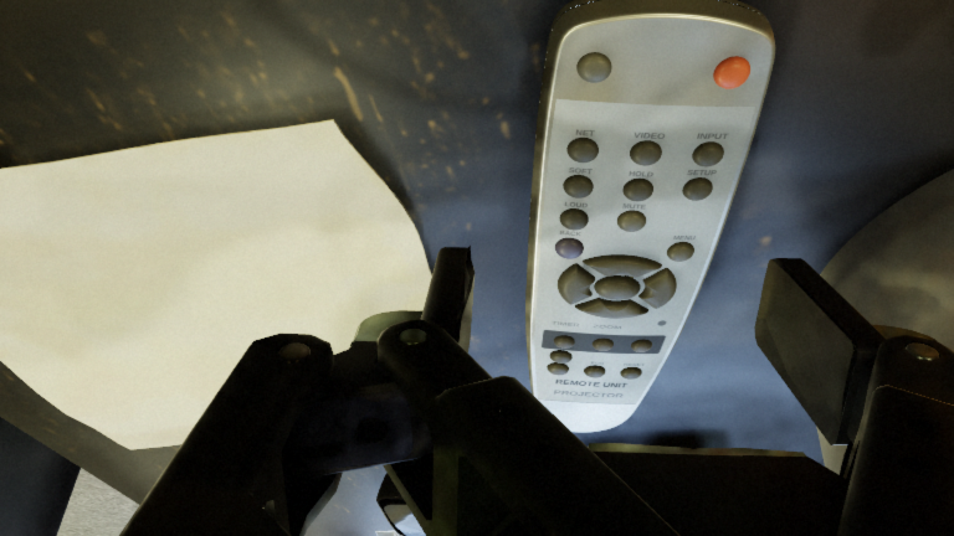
The sideways and vertical offset from the gripper's axis to the grey remote @ <630, 186> is 0.4 centimetres right and 2.0 centimetres up.
The horizontal offset in the image from the tool tip to the surface at <665, 416> is 4.4 centimetres right.
In the wrist camera view, aligning the jaws with the surface at <909, 231> takes a move of 7.9 centimetres right and 0.4 centimetres up.
Along the gripper's pointing direction, the grey remote @ <630, 186> lies ahead of the fingertips by 0.8 centimetres.
Looking down the gripper's axis, the fingertips are behind the surface at <665, 416> by 9.3 centimetres.
The axial distance from the jaws to the surface at <400, 273> is 4.8 centimetres.
The surface at <909, 231> lies ahead of the gripper tips, along the gripper axis, by 2.1 centimetres.
The surface at <400, 273> lies to the gripper's left.
